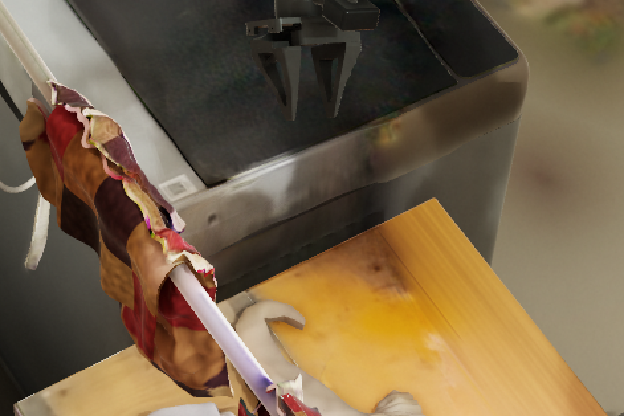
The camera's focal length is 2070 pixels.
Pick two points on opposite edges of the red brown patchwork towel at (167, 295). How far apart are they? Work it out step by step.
Physical span ≈ 31.0 cm
Opposite edges: (51, 113), (232, 398)
Span in pixels = sqrt((232 - 51)^2 + (398 - 113)^2) = 338 px
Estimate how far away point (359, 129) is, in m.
2.431
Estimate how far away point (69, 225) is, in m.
1.841
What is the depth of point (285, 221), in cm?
246.7
